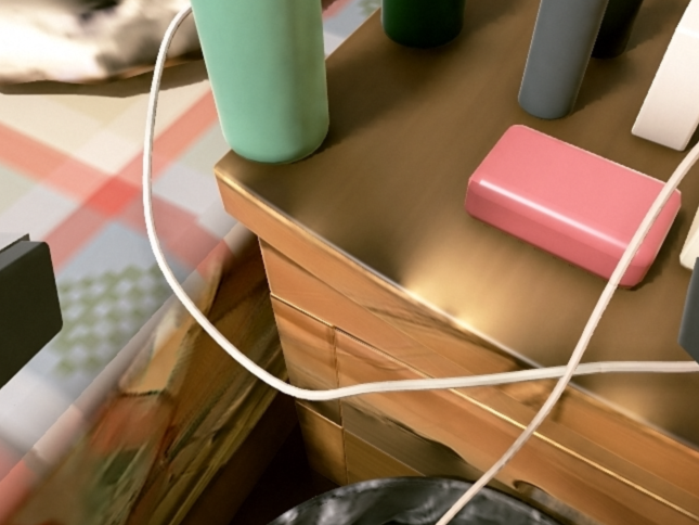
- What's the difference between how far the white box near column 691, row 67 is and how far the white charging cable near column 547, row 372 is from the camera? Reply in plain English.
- About 42 mm.
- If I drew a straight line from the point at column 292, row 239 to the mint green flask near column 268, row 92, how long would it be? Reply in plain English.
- I'd say 64 mm.
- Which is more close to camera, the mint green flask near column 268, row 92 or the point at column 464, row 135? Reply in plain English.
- The mint green flask near column 268, row 92 is nearer.
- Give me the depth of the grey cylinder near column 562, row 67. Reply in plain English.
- Estimated at 282 mm.
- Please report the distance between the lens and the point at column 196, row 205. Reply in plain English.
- The point at column 196, row 205 sits about 357 mm away.
